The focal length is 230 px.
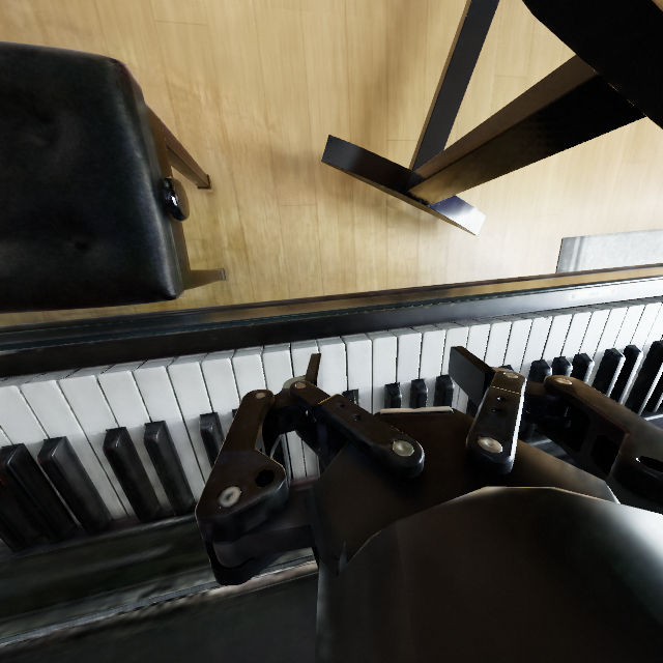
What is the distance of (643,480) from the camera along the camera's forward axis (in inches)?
2.38

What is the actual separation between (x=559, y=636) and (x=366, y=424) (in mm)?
56

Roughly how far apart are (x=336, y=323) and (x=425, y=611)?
0.606ft

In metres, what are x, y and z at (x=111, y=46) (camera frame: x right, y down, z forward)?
(-0.617, -0.799, 0.638)

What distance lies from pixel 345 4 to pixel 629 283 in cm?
109.4

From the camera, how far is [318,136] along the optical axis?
785 millimetres

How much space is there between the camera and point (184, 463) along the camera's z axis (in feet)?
0.669

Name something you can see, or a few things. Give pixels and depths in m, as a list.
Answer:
- piano (56,353): 0.174 m

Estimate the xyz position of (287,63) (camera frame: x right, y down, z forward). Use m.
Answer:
(-0.139, -0.843, 0.717)

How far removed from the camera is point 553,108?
333 mm

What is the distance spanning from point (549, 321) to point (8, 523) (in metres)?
0.504

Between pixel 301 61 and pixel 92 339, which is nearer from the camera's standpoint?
pixel 92 339

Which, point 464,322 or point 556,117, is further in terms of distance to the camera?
point 556,117

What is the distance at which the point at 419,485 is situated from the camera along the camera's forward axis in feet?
0.207

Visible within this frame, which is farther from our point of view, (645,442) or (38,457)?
(38,457)

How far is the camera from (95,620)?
152 millimetres

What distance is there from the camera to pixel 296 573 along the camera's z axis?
168mm

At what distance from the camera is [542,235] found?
1046mm
